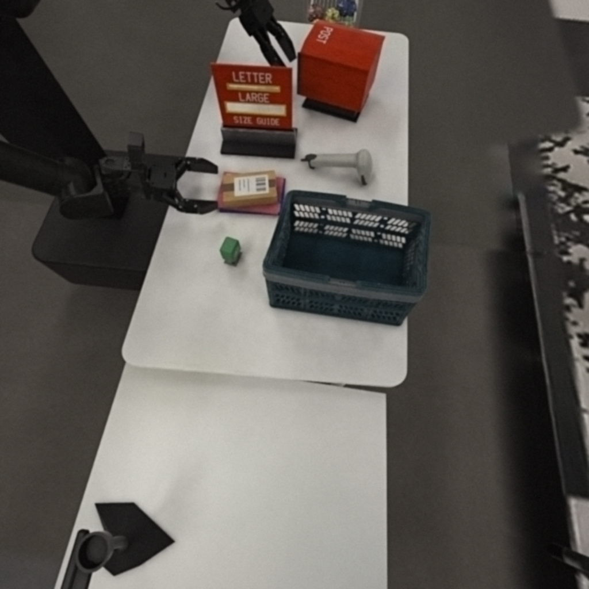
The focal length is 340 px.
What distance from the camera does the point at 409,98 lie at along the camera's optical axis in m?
2.147

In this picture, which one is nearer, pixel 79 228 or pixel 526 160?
pixel 79 228

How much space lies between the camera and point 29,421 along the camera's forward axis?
1.414 meters

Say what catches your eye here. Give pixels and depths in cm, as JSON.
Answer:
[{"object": "mailbox", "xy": [340, 62], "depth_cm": 86.1}, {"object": "carton", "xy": [247, 186], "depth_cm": 86.9}, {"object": "size guide", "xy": [285, 87], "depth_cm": 82.0}, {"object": "dark teal crate", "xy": [374, 277], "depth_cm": 81.4}]

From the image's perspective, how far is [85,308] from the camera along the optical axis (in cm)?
160.4

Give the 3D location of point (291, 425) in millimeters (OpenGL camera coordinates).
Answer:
(-7, -279, -723)

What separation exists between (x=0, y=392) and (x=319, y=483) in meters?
1.524

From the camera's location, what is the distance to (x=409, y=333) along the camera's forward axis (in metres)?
1.567

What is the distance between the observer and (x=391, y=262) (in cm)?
82.9

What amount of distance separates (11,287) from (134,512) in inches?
59.73

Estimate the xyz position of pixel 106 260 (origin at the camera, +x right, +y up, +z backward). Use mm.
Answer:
(-720, 131, -1301)

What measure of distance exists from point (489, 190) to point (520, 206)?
183 millimetres

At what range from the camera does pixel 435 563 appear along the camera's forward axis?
1.238 meters

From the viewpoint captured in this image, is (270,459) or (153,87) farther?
(153,87)

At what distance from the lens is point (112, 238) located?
1.338 metres

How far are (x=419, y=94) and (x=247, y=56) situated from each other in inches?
58.80

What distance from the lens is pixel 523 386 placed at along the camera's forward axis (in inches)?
58.25

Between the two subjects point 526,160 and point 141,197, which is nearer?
point 141,197
